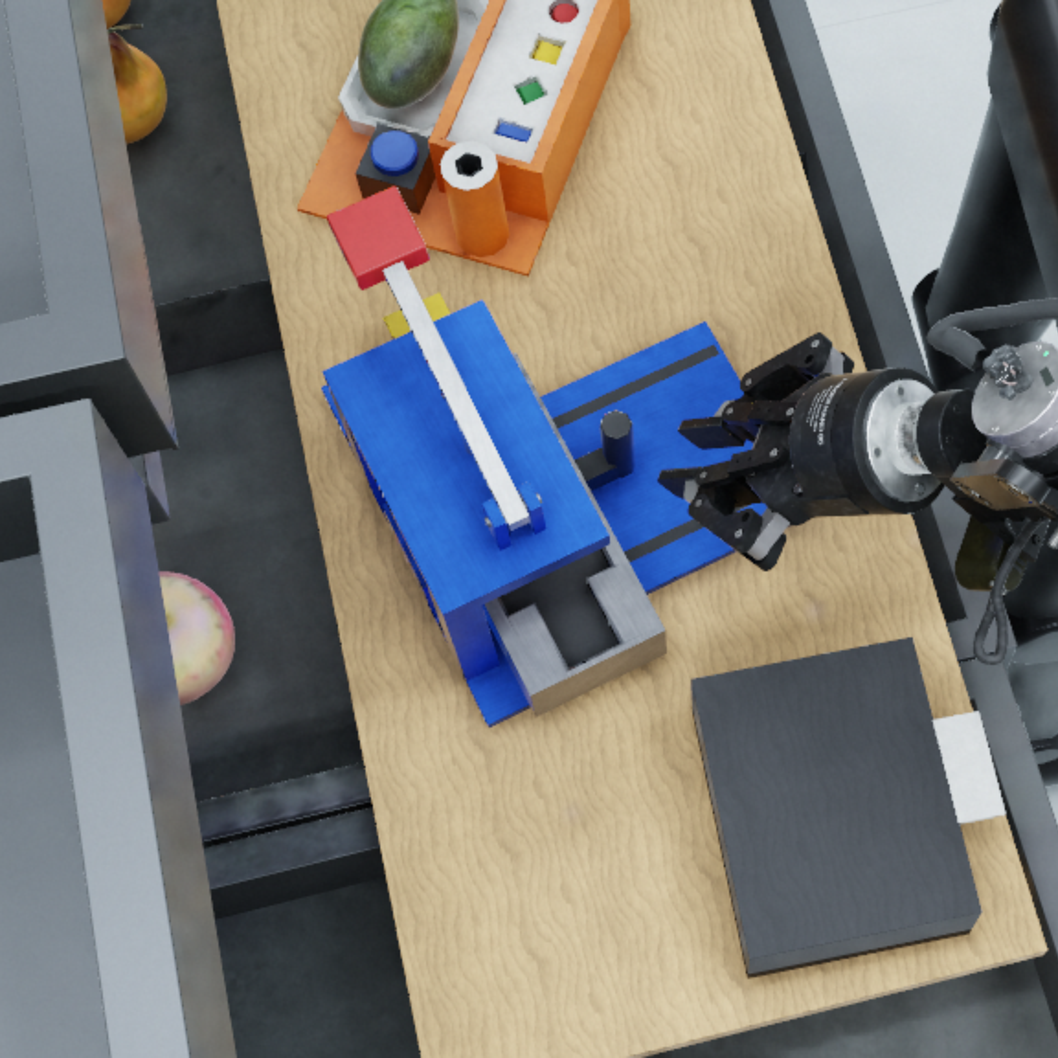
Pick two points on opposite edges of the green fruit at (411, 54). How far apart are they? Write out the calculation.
True size ≈ 6.1 cm
Endpoints: (358, 54), (453, 54)
Size in the image = 453 - 358 = 95 px
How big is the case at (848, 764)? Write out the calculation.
True size ≈ 16.7 cm
Endpoints: (826, 654), (886, 951)
Size in the image = sqrt((886 - 826)^2 + (951 - 654)^2) = 303 px
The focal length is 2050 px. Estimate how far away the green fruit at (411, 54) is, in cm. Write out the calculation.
Depth = focal length * true size / size in the image = 2050 * 6.1 / 95 = 131.6 cm
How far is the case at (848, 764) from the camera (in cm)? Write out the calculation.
Depth = focal length * true size / size in the image = 2050 * 16.7 / 303 = 113.0 cm
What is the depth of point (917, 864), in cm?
111.4
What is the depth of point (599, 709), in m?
1.21
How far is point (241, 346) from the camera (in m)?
1.39
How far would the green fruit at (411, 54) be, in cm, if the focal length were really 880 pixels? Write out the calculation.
Depth = focal length * true size / size in the image = 880 * 6.1 / 95 = 56.5 cm
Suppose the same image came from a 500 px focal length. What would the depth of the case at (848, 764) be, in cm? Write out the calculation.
Depth = focal length * true size / size in the image = 500 * 16.7 / 303 = 27.6 cm
